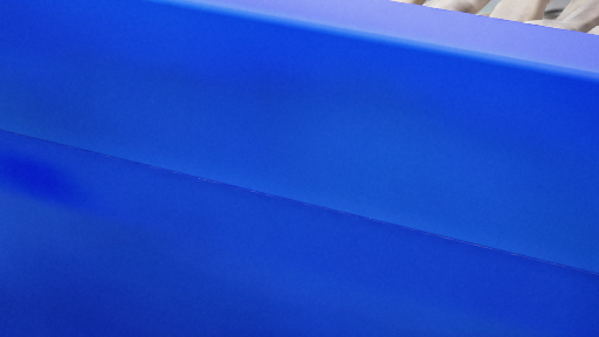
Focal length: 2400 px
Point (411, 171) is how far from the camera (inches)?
About 16.8 inches.
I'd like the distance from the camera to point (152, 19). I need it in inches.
Close to 18.0 inches.
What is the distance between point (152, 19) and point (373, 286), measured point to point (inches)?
Close to 2.6 inches.
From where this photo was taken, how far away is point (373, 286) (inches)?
18.1 inches.
